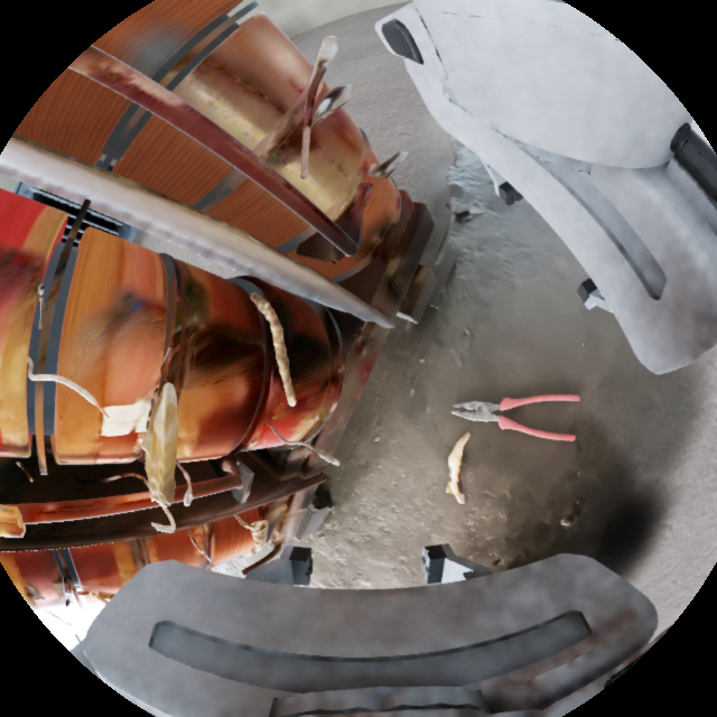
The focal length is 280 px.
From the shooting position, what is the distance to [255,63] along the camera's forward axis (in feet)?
0.366

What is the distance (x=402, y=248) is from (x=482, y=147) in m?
0.281

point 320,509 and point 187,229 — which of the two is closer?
point 187,229

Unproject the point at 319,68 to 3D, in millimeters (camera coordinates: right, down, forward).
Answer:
(-31, -234, 142)

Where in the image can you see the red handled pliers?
(487, 416)

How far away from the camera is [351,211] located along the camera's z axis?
0.255m

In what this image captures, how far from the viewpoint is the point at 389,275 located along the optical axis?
0.398 meters

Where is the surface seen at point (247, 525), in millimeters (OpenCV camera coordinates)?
(-149, 224, 314)

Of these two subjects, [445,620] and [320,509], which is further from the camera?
[320,509]

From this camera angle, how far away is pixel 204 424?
0.698 ft

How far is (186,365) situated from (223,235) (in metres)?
0.100

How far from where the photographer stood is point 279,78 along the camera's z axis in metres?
0.133

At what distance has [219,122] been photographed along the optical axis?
132 mm

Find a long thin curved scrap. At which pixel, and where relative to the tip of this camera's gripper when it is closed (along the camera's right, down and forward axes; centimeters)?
(457,449), offset (15.6, 3.5, 29.2)

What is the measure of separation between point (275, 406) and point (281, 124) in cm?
26.0

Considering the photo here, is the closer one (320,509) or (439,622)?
(439,622)

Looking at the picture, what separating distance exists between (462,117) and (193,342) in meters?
0.235

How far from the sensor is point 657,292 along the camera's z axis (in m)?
0.057

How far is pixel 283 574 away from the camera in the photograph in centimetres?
11.1
